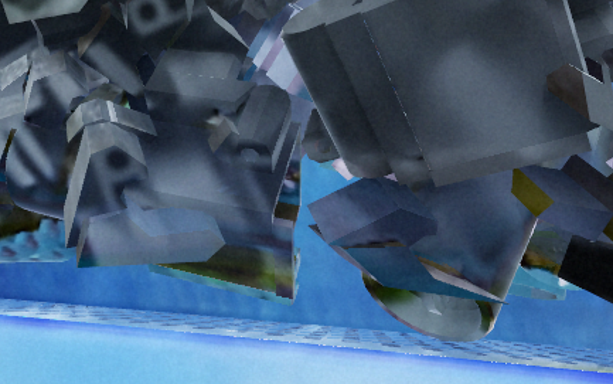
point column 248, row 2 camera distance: 14.9 centimeters
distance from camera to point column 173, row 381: 10.3 centimeters
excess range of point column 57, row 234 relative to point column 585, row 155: 3.0 centimeters
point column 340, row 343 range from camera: 11.6 centimeters
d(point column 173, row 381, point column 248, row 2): 9.6 centimeters
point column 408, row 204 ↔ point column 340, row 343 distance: 3.0 centimeters
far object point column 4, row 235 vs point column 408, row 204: Point column 4, row 235
